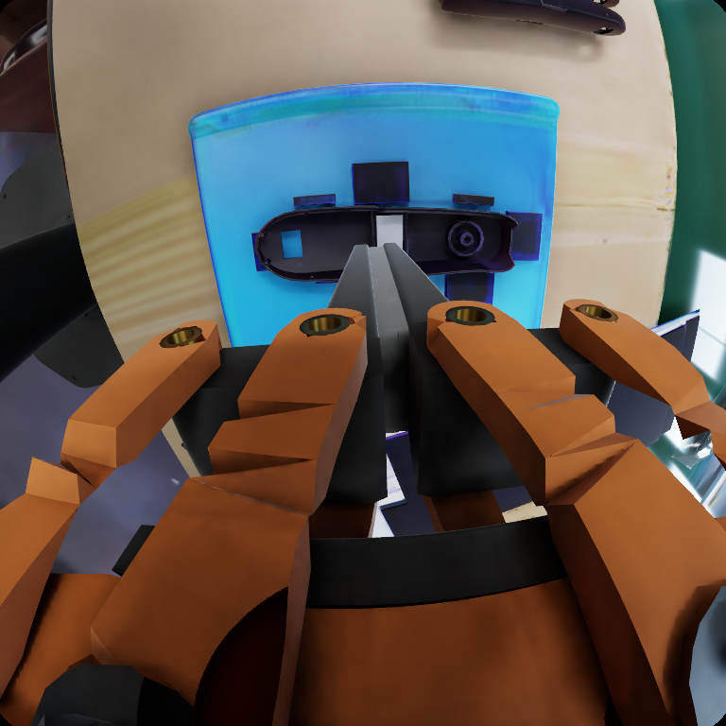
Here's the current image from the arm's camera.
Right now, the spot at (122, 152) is 14.1 centimetres from the gripper tips.
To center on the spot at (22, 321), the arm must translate left.
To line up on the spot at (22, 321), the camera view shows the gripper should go down.
